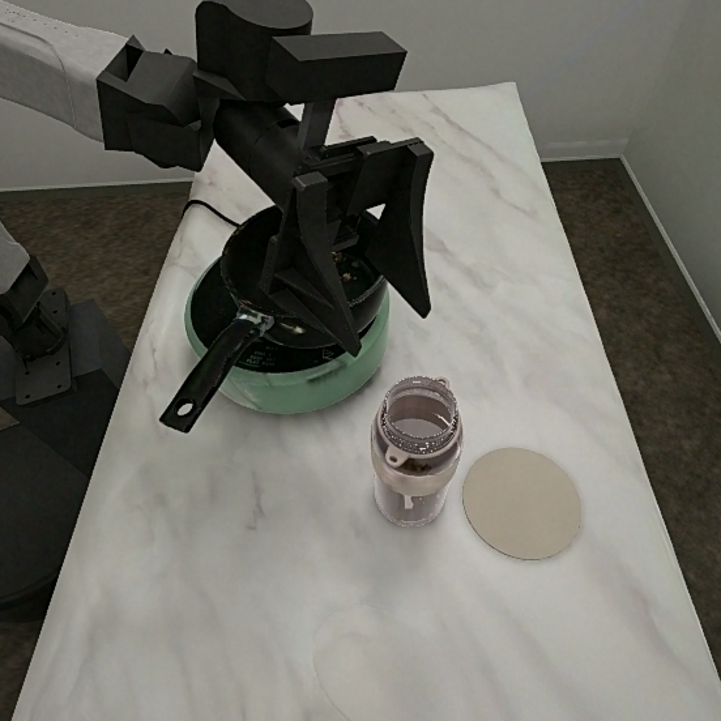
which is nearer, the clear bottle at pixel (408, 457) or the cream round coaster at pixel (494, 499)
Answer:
the clear bottle
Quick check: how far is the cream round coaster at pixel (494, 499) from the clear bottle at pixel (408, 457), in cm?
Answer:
~20.0cm
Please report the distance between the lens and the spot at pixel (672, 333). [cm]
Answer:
~157.8cm
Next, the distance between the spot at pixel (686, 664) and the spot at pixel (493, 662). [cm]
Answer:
~17.5cm
